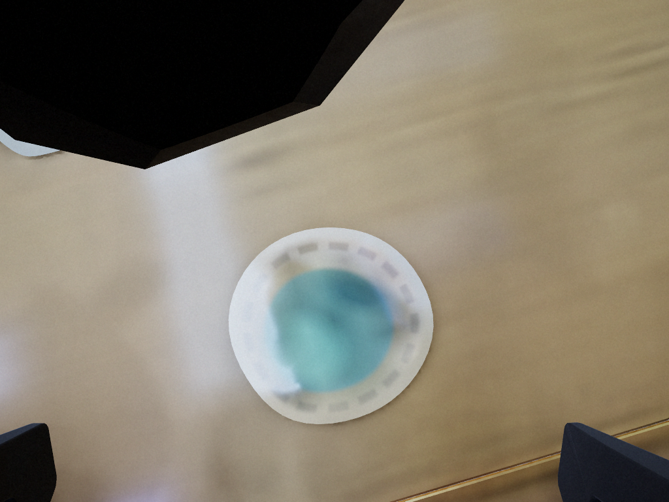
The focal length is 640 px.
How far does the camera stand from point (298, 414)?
0.20m

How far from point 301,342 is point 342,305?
17mm

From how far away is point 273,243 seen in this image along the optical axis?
0.678ft

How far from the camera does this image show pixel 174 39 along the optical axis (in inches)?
0.81

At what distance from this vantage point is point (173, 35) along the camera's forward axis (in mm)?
21

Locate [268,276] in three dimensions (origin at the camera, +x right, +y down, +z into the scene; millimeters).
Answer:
(-21, 8, 205)

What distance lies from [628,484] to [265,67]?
0.10 metres

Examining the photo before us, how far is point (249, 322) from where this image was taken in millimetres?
204

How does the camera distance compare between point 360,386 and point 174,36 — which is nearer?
point 174,36

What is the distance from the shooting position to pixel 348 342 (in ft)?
0.66

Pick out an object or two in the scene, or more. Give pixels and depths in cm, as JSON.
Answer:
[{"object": "round sticker", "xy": [321, 309], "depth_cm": 20.4}]

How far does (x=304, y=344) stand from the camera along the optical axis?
20.2cm

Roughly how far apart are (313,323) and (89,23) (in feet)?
0.61

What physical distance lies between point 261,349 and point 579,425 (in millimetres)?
108

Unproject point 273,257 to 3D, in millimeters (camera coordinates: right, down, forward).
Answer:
(-20, 2, 206)

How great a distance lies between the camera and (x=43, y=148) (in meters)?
0.21

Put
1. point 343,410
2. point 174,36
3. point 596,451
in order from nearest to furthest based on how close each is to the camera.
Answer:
point 174,36 → point 596,451 → point 343,410
